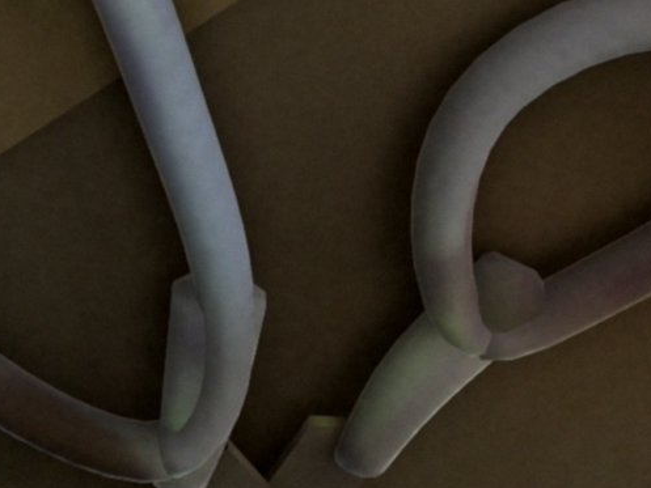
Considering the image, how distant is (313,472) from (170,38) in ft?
0.223

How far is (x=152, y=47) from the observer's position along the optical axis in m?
0.096

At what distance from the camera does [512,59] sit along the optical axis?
101 millimetres

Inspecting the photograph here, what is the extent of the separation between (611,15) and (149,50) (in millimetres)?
41

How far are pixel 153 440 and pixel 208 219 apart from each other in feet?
0.120

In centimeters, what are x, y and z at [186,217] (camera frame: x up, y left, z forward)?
(0.3, 1.4, 10.8)

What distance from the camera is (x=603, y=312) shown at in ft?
0.394

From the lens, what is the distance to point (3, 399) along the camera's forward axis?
4.82 inches

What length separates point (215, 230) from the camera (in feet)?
0.358

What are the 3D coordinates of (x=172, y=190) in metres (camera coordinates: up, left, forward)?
(0.005, 0.015, 0.106)

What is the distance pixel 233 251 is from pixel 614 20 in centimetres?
4.2

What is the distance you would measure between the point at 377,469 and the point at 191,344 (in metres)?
0.032

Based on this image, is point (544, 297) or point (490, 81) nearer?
point (490, 81)

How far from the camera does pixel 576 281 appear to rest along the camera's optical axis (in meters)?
0.121

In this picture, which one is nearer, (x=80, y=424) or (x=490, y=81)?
(x=490, y=81)

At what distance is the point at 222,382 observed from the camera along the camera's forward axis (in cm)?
12.2

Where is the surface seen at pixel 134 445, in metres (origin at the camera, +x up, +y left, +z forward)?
(-0.024, 0.023, 0.131)

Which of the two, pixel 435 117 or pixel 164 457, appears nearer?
pixel 435 117

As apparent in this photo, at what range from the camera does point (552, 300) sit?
12.2 cm

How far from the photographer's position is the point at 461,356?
0.124 m

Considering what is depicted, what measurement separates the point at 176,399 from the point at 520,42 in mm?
57
